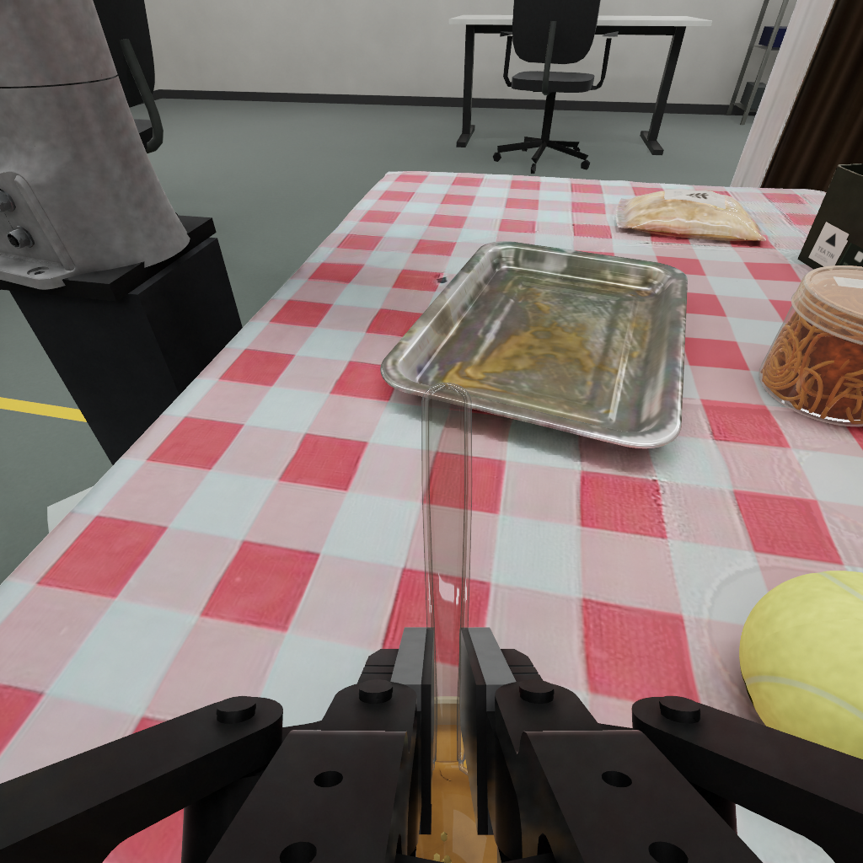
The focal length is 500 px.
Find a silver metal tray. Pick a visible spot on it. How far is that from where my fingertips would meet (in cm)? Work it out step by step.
Where the fingertips would meet: at (448, 684), depth ≈ 10.8 cm
Silver metal tray: at (564, 383), depth ≈ 34.1 cm
Forward = object depth - fingertip depth = 34.1 - 10.8 = 23.3 cm
Right of the fingertips ≈ 8.7 cm
Down from the fingertips ≈ -8.7 cm
Total distance = sqrt(forward^2 + right^2 + down^2) = sqrt(23.3^2 + 8.7^2 + (-8.7)^2) = 26.3 cm
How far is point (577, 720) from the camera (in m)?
0.07
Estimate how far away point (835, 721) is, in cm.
14.2
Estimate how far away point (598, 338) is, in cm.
38.5
